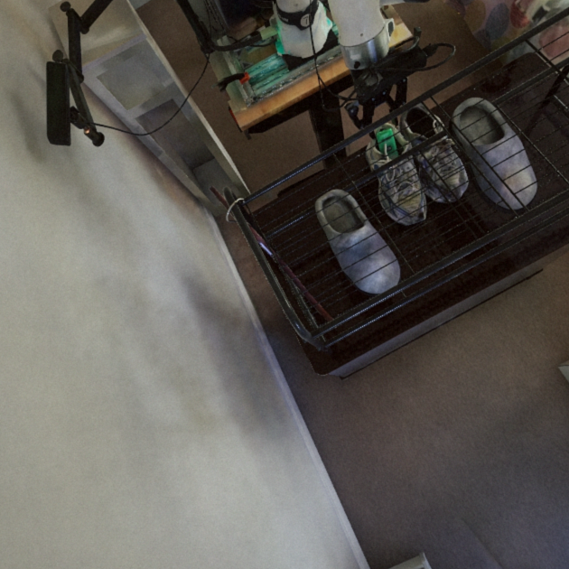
[request] Is it the black metal shoe rack at pixel (259, 256) or the spot at pixel (465, 280) that's closer to the camera?
[reply] black metal shoe rack at pixel (259, 256)
[request] Is it the spot at pixel (454, 128) or the spot at pixel (331, 26) that's closer to the camera?
[reply] spot at pixel (454, 128)
[request] Is it the spot at pixel (553, 248) or the spot at pixel (155, 101) that's closer to the camera?
[reply] spot at pixel (553, 248)
